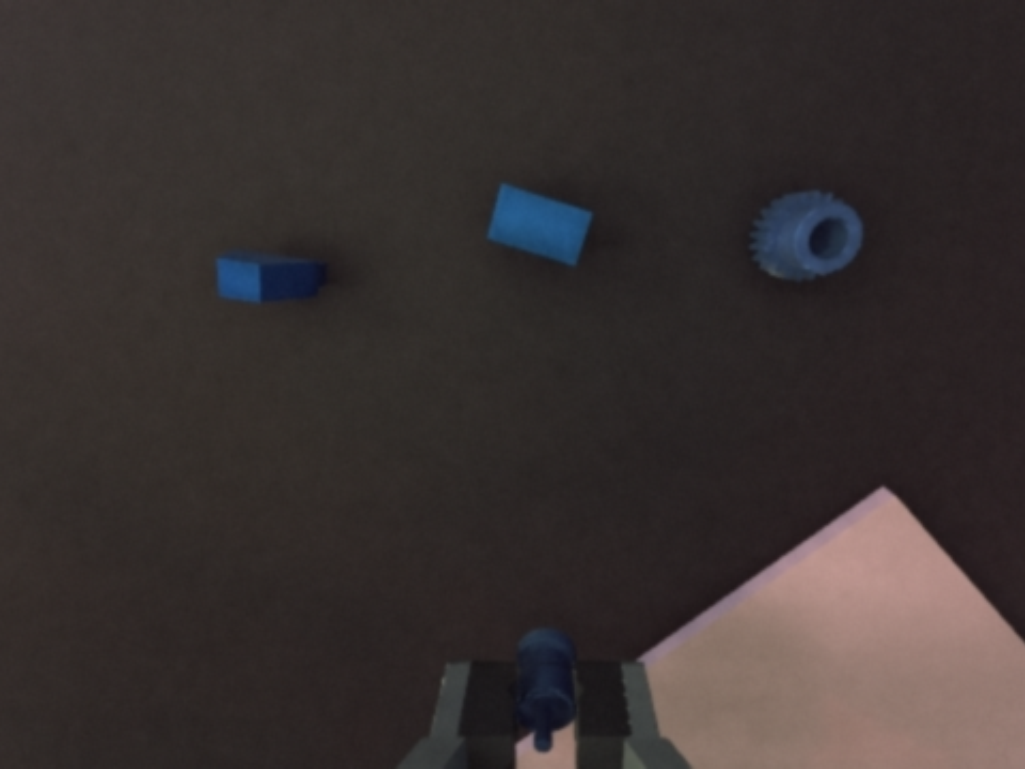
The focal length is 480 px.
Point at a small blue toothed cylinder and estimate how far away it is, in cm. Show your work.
Location: (789, 236)
Opposite edges: (798, 192), (813, 279)
Apparent size = √((813 − 798)² + (279 − 192)²) = 88 px
True size ≈ 2.2 cm
Distance = focal length × true size ÷ apparent size = 480 × 2.2 ÷ 88 = 12.0 cm
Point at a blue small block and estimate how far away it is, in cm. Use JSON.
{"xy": [233, 274], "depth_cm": 11.1}
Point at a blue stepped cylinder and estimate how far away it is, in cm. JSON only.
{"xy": [543, 667], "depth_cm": 10.1}
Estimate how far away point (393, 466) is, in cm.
15.6
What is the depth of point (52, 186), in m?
0.129
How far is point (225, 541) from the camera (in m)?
0.166
